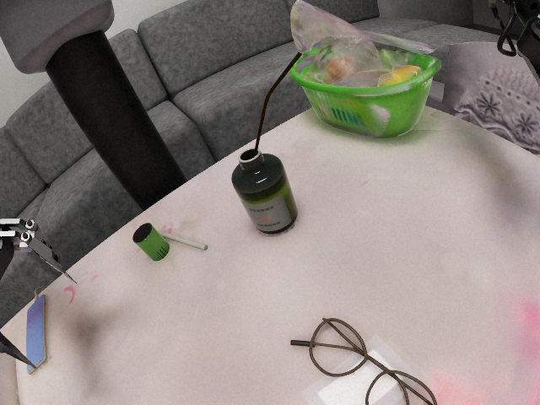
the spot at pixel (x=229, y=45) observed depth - 121 cm.
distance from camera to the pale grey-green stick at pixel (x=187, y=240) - 33 cm.
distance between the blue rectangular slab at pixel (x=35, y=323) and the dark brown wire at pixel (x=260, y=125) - 53 cm.
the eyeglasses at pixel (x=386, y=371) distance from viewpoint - 15 cm.
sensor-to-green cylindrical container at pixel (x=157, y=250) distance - 32 cm.
